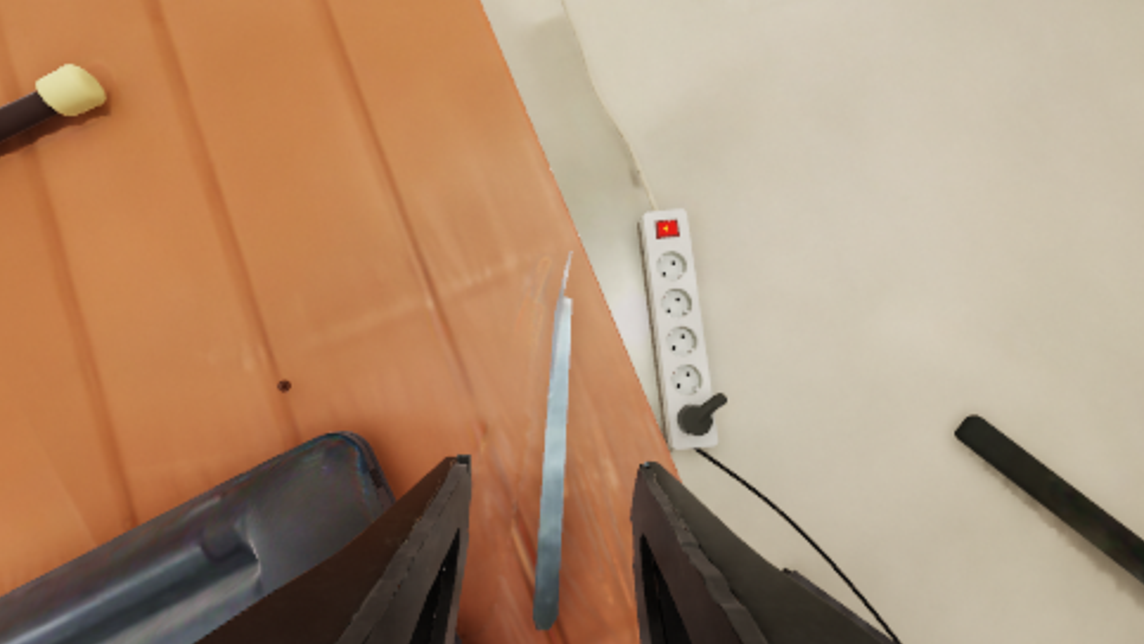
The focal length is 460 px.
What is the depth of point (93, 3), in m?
0.171
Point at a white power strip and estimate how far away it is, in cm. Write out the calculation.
Pixel: (697, 408)
Edge pixels: (669, 211), (698, 447)
Size in pixels = sqrt((698 - 669)^2 + (447 - 211)^2) = 238 px
Physical size ≈ 29.6 cm
Distance = focal length * physical size / size in pixels = 460 * 29.6 / 238 = 57.2 cm
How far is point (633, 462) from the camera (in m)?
0.148
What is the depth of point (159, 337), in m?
0.156
